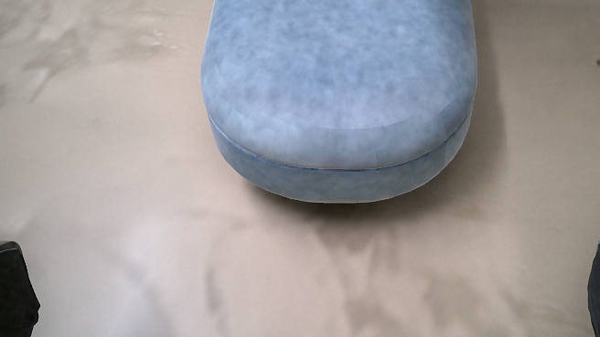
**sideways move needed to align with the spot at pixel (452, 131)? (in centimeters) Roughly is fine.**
Should be 3 cm to the right.

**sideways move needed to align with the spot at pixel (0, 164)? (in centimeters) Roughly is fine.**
Should be 8 cm to the left.

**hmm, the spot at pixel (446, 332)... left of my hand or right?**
Right, that's it.

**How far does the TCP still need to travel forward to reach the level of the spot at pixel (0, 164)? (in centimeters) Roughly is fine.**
That'd be 6 cm.

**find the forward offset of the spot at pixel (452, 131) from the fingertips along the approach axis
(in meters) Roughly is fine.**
Around 0.04 m to go.

